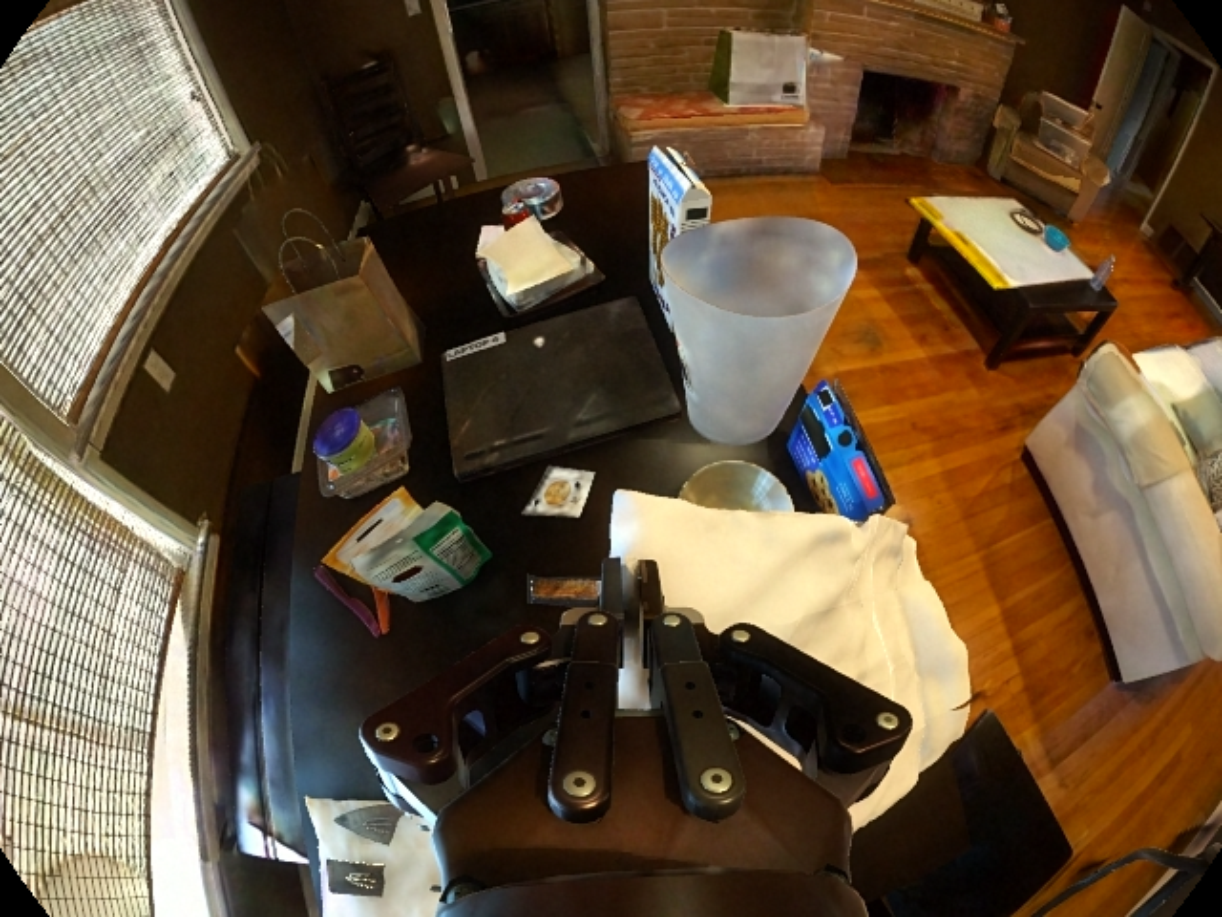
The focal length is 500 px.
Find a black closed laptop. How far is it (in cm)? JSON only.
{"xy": [545, 407], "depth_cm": 82.5}
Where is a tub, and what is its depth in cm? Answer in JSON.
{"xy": [348, 426], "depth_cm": 71.3}
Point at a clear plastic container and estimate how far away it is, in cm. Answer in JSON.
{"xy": [390, 438], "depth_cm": 77.2}
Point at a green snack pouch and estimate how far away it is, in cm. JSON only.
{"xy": [396, 562], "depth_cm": 54.9}
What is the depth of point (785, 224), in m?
0.602
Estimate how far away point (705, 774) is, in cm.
8.0
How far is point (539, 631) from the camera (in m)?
0.131
